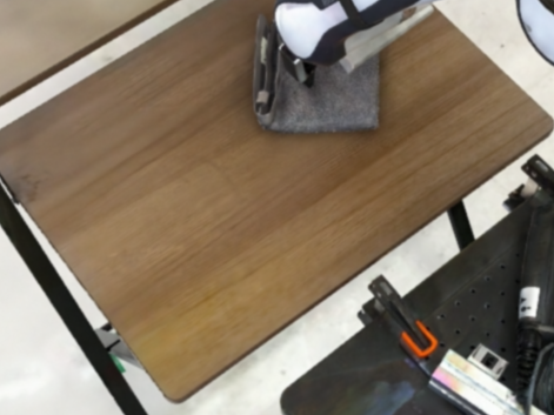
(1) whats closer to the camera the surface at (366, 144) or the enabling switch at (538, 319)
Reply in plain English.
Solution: I'd say the enabling switch at (538, 319).
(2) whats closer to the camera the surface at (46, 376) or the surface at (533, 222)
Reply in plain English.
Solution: I'd say the surface at (533, 222).
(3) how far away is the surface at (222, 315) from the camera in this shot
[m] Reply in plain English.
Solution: Around 1.20 m.
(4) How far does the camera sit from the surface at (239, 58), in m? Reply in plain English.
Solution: I'd estimate 1.38 m.
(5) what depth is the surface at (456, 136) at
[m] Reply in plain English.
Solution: Depth: 1.32 m.
